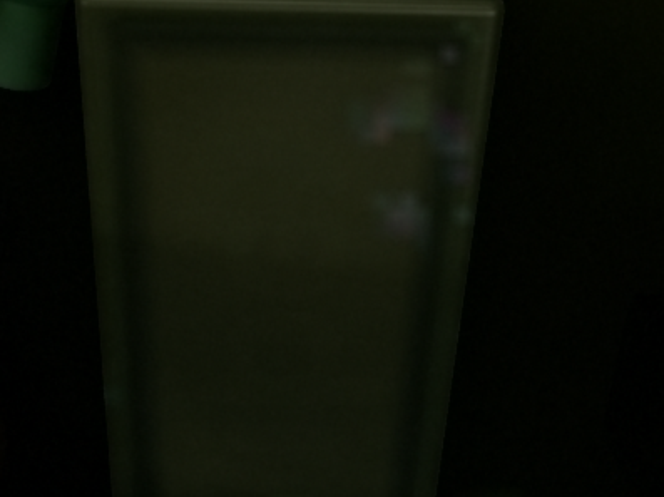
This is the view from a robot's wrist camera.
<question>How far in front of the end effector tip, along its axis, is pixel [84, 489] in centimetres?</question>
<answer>3.9cm</answer>
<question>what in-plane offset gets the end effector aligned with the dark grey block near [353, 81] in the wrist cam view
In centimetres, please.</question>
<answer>0.7cm to the right; 2.8cm up</answer>
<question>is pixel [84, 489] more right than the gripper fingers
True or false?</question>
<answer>False</answer>
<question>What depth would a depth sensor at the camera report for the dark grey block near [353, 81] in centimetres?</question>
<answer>11.1cm</answer>
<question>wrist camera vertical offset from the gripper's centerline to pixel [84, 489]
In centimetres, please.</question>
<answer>6.9cm down</answer>
